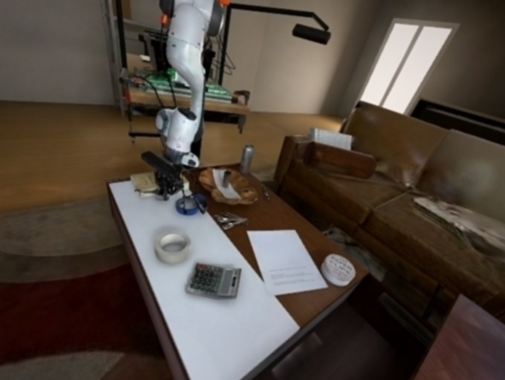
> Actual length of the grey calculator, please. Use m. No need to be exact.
0.14
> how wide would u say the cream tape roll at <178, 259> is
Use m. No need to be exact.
0.10
